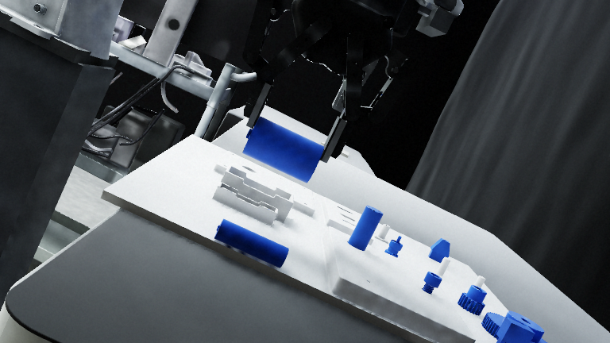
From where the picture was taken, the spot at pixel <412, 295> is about 496mm away.
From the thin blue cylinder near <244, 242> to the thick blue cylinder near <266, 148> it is 104mm.
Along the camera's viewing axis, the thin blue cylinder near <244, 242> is 445mm out.
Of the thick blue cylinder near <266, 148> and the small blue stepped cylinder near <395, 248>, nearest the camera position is the thick blue cylinder.
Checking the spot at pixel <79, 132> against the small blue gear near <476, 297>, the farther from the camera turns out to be the spot at pixel <79, 132>.
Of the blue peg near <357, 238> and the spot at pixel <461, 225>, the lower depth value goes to the blue peg near <357, 238>.
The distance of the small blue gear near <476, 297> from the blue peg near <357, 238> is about 128mm.
